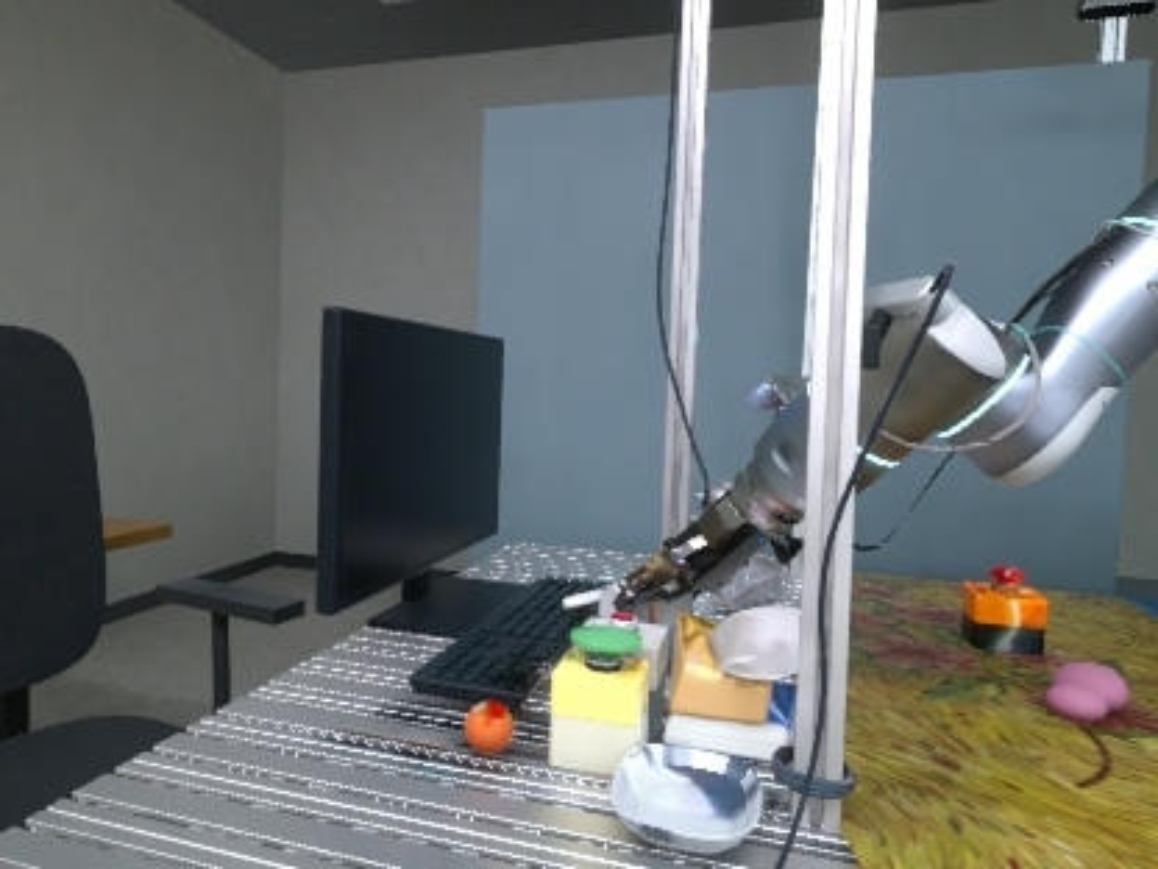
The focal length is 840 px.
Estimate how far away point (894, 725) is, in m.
0.760
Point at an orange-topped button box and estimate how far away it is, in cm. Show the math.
Pixel: (1020, 633)
Opposite edges: (1001, 651), (1008, 565)
Size in the image = sqrt((1008 - 1001)^2 + (651 - 565)^2) = 86 px
Actual size ≈ 10.0 cm
Distance = focal length * actual size / size in the image = 840 * 10.0 / 86 = 97.7 cm
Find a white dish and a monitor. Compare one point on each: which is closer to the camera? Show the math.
White dish: at (680, 811), depth ≈ 58.5 cm
Monitor: at (441, 483), depth ≈ 113.2 cm
Comparison: 58.5 < 113.2
Answer: white dish
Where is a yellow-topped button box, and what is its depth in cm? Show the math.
Pixel: (597, 745)
Opposite edges: (596, 773), (603, 624)
Size in the image = sqrt((603 - 596)^2 + (773 - 624)^2) = 149 px
Actual size ≈ 11.3 cm
Distance = focal length * actual size / size in the image = 840 * 11.3 / 149 = 63.7 cm
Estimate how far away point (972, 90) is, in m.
1.356
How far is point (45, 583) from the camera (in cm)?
132.8
